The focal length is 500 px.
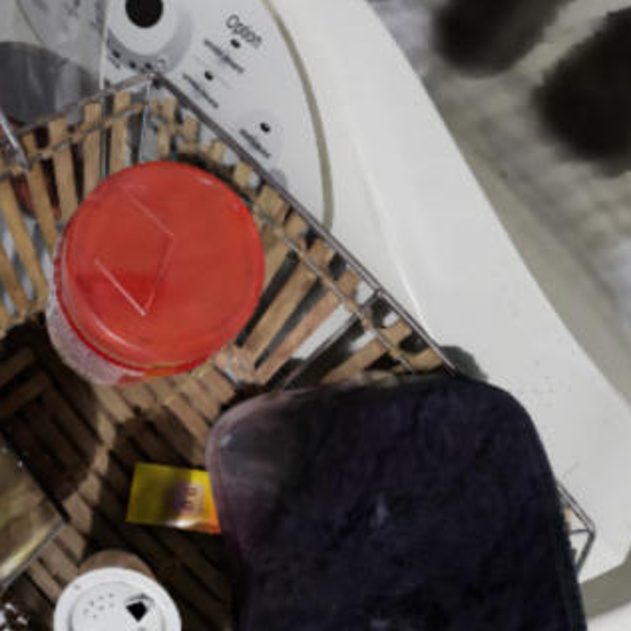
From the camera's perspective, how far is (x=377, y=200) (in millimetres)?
235

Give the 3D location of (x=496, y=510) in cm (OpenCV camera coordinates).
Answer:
(8.0, 8.4, 19.8)

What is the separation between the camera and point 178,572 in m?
0.220

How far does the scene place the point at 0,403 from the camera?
215 mm

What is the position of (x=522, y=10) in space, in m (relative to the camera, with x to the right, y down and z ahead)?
(0.199, -0.271, 0.373)

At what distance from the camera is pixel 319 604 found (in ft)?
0.675

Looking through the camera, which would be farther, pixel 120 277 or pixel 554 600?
pixel 554 600

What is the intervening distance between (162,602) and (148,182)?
0.134 metres

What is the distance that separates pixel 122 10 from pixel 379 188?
0.636 feet

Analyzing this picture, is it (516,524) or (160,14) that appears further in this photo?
(160,14)

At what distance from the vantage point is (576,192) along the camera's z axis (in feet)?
1.501

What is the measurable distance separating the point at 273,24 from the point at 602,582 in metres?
0.402

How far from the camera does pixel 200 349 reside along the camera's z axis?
0.144 m

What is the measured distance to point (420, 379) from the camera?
0.697ft

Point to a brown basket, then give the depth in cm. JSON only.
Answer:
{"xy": [44, 405], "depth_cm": 23.0}

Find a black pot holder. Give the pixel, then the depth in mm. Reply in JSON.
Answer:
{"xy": [434, 556], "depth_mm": 200}

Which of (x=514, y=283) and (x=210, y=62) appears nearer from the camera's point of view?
(x=210, y=62)

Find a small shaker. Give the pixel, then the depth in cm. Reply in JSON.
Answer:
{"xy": [144, 622], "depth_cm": 13.4}

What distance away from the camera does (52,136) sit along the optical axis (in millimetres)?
198

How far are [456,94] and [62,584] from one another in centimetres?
52.9
